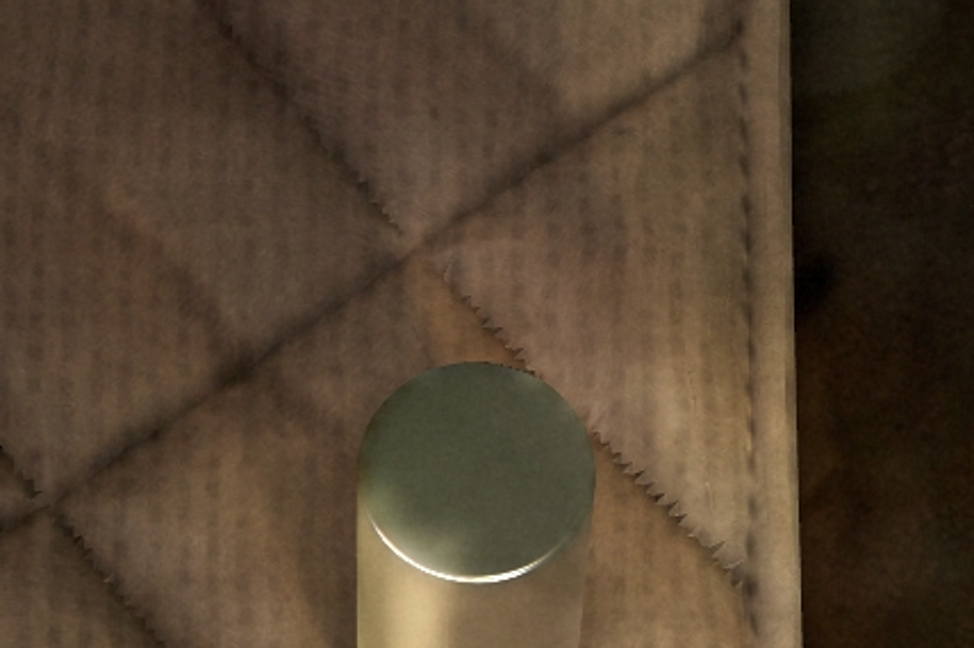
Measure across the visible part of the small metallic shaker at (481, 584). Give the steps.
True size ≈ 2.4 cm
Edges: (357, 584), (584, 584)
Size in pixels = 584 − 357 = 227 px
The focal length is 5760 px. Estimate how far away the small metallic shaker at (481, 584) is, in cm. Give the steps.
Distance = focal length × true size / size in pixels = 5760 × 2.4 / 227 = 60.9 cm
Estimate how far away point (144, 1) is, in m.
0.69
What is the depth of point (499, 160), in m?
0.68
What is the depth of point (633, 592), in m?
0.66
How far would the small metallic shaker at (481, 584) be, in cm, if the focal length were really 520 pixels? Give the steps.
Distance = focal length × true size / size in pixels = 520 × 2.4 / 227 = 5.5 cm
